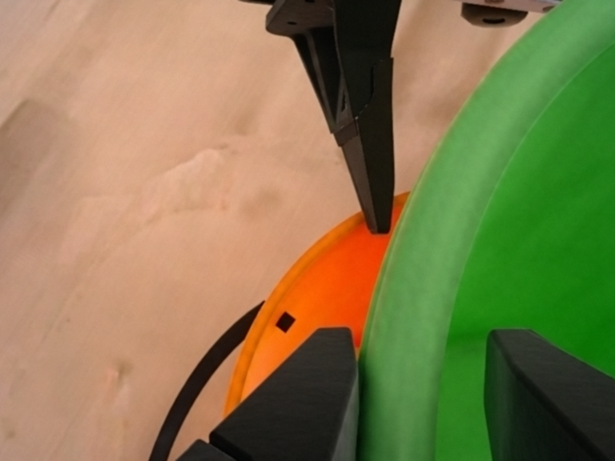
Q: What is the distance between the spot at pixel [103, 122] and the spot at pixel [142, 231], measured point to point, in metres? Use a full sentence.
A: The spot at pixel [103, 122] and the spot at pixel [142, 231] sit about 0.055 m from each other.
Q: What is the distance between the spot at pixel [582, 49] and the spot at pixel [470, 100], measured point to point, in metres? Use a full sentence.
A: The spot at pixel [582, 49] and the spot at pixel [470, 100] sit about 0.016 m from each other.
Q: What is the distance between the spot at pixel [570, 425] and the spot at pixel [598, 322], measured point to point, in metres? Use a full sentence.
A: The spot at pixel [570, 425] and the spot at pixel [598, 322] sit about 0.169 m from each other.
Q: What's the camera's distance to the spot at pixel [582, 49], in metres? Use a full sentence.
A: The camera sees the spot at pixel [582, 49] at a depth of 0.109 m.
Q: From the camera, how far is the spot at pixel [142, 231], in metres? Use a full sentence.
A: The estimated depth of the spot at pixel [142, 231] from the camera is 0.407 m.
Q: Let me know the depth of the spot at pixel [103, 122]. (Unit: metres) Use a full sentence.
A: From the viewpoint of this photo, the spot at pixel [103, 122] is 0.420 m away.
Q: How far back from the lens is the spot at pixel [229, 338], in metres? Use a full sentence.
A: Seen from the camera, the spot at pixel [229, 338] lies at a depth of 0.309 m.
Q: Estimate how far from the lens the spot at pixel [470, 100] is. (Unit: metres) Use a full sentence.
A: The image puts the spot at pixel [470, 100] at a depth of 0.105 m.
